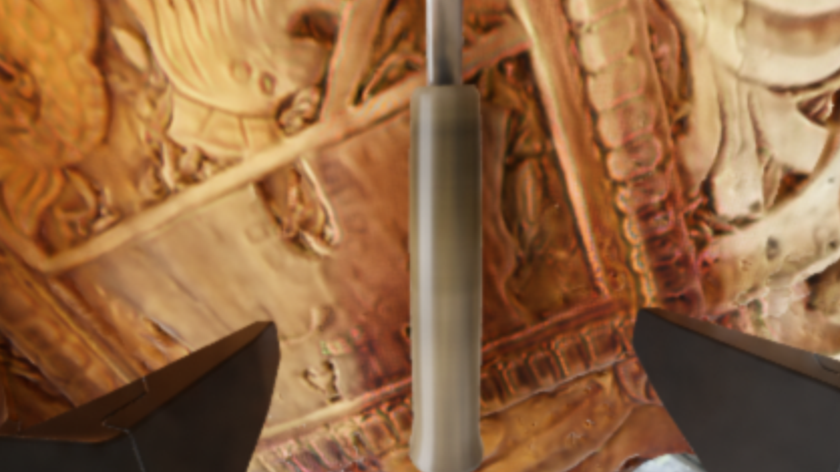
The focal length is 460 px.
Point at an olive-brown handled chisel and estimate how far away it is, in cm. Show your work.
Location: (439, 209)
Opposite edges: (410, 128), (479, 128)
Apparent size = 479 - 410 = 69 px
Real size: about 1.7 cm
Distance from the camera = focal length * real size / apparent size = 460 * 1.7 / 69 = 11.3 cm
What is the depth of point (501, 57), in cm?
12.0
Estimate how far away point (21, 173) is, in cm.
12.8
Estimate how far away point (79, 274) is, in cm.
14.1
